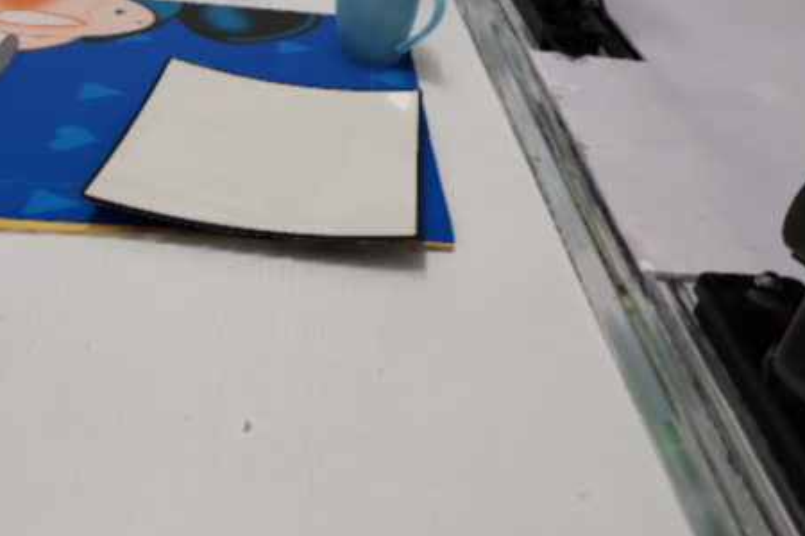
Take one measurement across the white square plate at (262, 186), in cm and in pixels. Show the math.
True size: about 21.8 cm
Opposite edges: (122, 133), (421, 173)
Size in the image = sqrt((421 - 122)^2 + (173 - 133)^2) = 302 px
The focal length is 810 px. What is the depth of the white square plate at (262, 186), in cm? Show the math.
Distance = focal length * true size / size in the image = 810 * 21.8 / 302 = 58.5 cm
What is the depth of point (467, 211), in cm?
58.7
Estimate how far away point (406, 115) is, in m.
0.655
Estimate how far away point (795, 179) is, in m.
0.680
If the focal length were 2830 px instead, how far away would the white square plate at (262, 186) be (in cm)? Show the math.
Distance = focal length * true size / size in the image = 2830 * 21.8 / 302 = 204.3 cm
